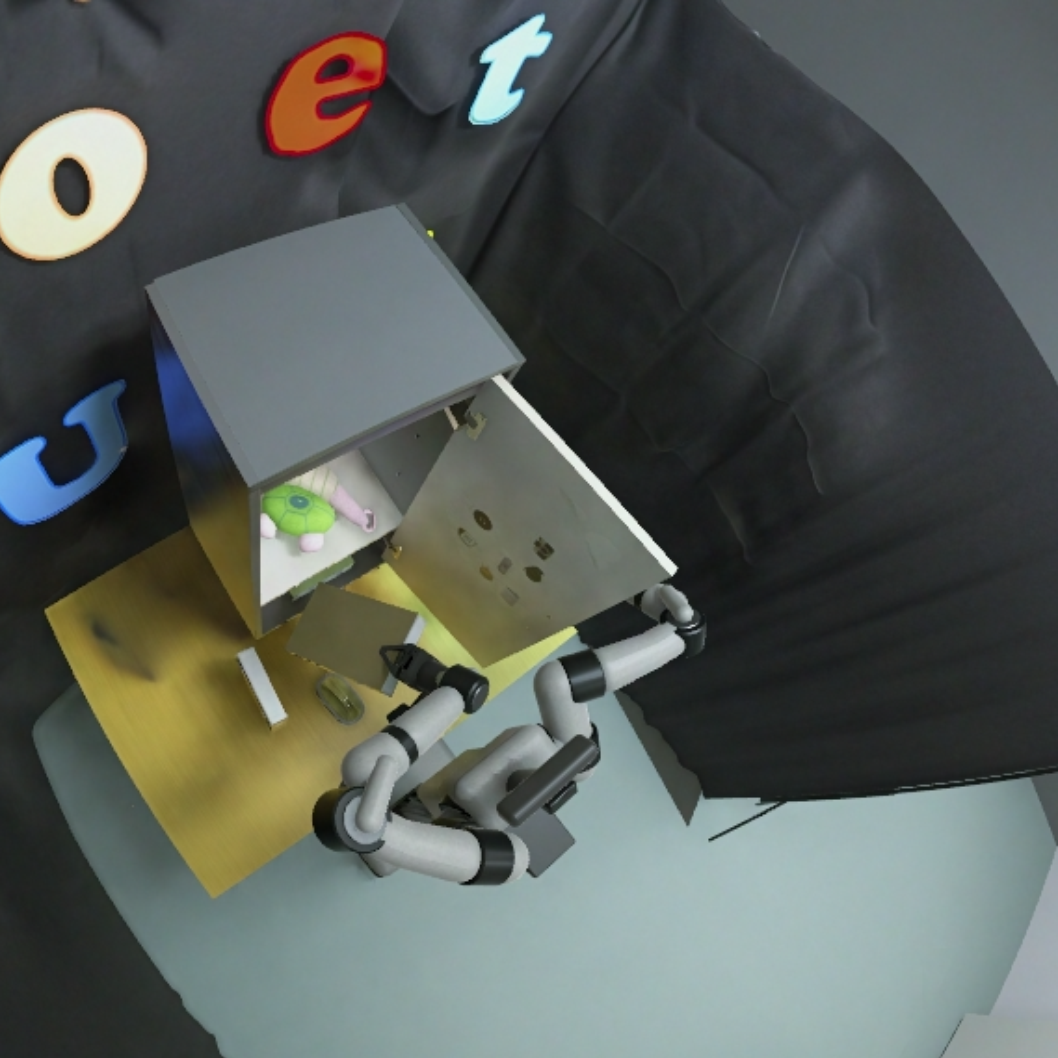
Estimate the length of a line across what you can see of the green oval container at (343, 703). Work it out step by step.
Physical span ≈ 13.9 cm
Edge pixels: (321, 676), (358, 721)
Apparent span = √((358 − 321)² + (721 − 676)²) = 58 px
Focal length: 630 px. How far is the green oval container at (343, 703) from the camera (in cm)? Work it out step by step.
Depth = focal length × physical span / apparent span = 630 × 13.9 / 58 = 151.0 cm
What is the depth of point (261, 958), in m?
1.720
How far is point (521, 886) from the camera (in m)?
2.168
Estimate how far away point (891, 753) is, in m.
1.680
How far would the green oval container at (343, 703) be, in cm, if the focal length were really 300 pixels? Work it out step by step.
Depth = focal length × physical span / apparent span = 300 × 13.9 / 58 = 71.9 cm
